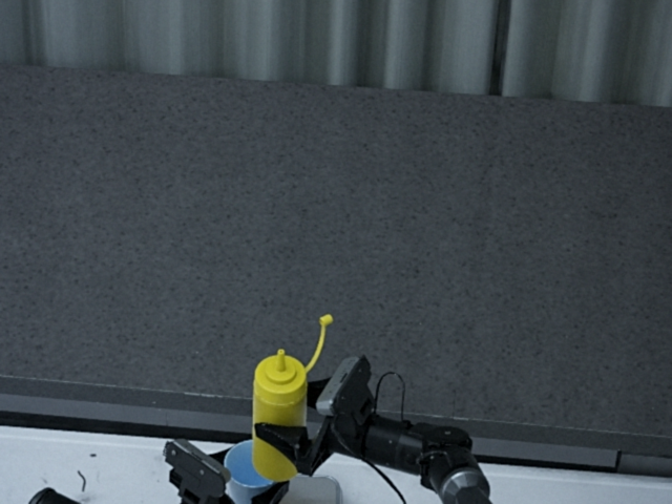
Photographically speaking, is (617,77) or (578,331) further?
(617,77)

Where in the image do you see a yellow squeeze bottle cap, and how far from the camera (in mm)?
(291,385), 2996 mm

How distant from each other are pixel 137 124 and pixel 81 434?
1.629 feet

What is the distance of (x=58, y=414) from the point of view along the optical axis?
11.024ft

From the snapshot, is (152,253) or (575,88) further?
(575,88)

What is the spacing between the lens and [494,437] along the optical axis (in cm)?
328.5

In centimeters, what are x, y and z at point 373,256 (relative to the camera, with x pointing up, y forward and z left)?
(-0.6, 345.5, -5.0)

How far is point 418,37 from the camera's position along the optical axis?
3654 mm

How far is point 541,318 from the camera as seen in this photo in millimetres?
3388

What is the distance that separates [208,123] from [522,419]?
0.672 m

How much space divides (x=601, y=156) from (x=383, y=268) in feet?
1.240

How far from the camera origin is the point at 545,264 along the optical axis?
345.6cm

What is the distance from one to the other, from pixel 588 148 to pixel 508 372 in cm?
43.7

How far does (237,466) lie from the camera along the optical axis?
3200mm

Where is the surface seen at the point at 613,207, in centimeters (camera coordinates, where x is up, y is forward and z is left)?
(6.1, 353.4, -37.9)

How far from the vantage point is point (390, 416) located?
10.741ft

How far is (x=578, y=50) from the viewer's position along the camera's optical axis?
3.642 metres
